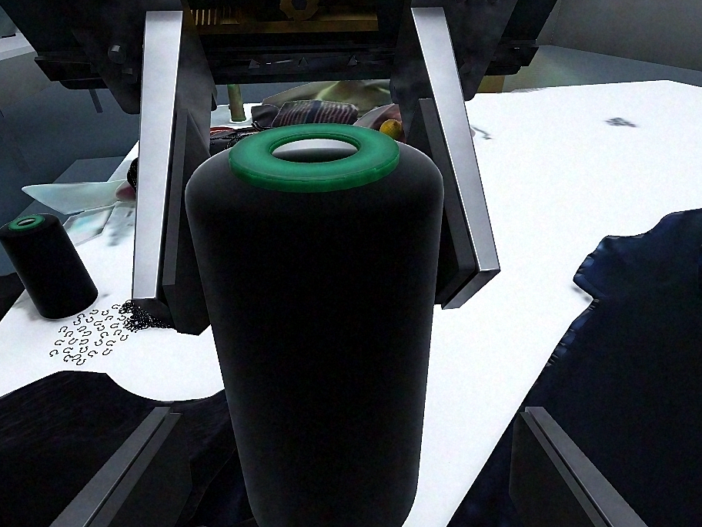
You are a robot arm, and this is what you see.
<question>What's the camera's distance to the black thread cone seen at (322, 451) (cm)?</question>
<answer>7.7</answer>
<question>Depth of the olive green cylinder seen at (235, 111) from the viewer (cm)?</question>
<answer>107.2</answer>
<question>What's the depth to the point at (455, 196) (cm)?</question>
<answer>7.3</answer>
